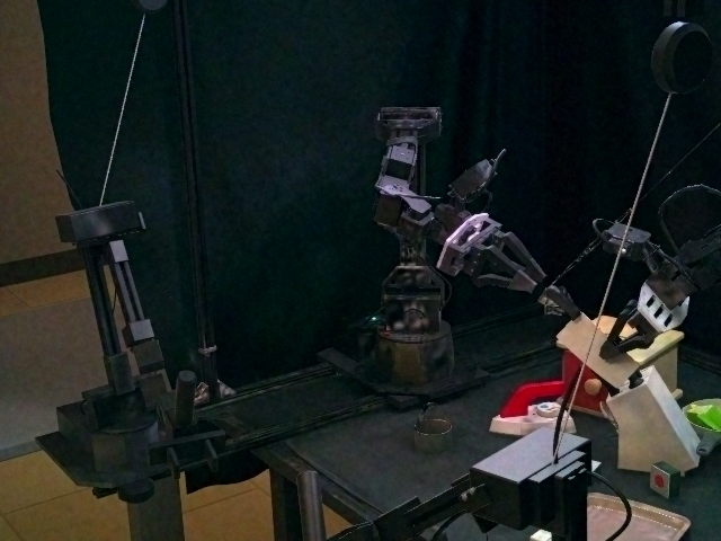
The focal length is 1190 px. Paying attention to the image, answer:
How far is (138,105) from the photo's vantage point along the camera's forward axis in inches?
70.89

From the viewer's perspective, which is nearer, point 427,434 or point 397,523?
point 397,523

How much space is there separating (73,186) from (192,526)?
148.2cm

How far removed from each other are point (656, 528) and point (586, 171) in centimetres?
84.3

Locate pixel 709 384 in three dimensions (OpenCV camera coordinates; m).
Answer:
(0.575, 0.189, 1.966)

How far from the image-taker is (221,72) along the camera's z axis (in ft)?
6.03

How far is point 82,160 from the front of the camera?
6.005ft

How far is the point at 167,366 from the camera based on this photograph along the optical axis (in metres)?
1.93

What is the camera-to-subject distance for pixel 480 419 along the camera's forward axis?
6.146 feet

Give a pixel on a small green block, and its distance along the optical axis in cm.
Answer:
(661,475), 161.4 cm

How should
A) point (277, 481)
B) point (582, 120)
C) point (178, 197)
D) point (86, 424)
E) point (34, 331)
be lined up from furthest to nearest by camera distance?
point (34, 331)
point (582, 120)
point (277, 481)
point (178, 197)
point (86, 424)

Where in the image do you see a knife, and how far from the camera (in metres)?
[572,335], 1.544 metres

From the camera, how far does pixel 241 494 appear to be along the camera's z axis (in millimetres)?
3255

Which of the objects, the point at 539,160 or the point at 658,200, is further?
the point at 539,160

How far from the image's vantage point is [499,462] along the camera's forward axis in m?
0.91

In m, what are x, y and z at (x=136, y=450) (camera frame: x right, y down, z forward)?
(-0.317, 0.255, 1.690)

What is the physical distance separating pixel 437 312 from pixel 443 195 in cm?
28.3

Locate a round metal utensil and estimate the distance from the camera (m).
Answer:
[437, 441], 1.761 m

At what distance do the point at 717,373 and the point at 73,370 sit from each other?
1161mm

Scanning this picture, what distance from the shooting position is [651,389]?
1648 mm
